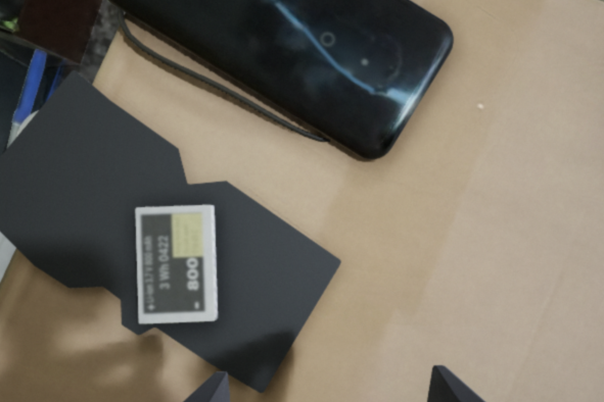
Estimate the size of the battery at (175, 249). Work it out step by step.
True size ≈ 5.0 cm
Edge pixels: (174, 206), (178, 322)
Size in pixels = √((178 − 174)² + (322 − 206)²) = 116 px
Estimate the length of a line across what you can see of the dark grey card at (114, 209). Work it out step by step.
True size ≈ 15.3 cm
Edge pixels: (15, 139), (295, 339)
Size in pixels = √((295 − 15)² + (339 − 139)²) = 344 px
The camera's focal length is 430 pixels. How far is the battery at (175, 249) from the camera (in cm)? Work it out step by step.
Depth = focal length × true size ÷ size in pixels = 430 × 5.0 ÷ 116 = 18.5 cm
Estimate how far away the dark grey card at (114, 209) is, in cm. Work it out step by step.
Depth = focal length × true size ÷ size in pixels = 430 × 15.3 ÷ 344 = 19.1 cm
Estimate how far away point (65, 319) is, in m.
0.192
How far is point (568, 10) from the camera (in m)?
0.198
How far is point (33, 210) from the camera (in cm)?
19.1
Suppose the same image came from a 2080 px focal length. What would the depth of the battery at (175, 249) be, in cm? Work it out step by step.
Depth = focal length × true size ÷ size in pixels = 2080 × 5.0 ÷ 116 = 89.7 cm
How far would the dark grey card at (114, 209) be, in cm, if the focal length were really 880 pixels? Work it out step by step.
Depth = focal length × true size ÷ size in pixels = 880 × 15.3 ÷ 344 = 39.1 cm
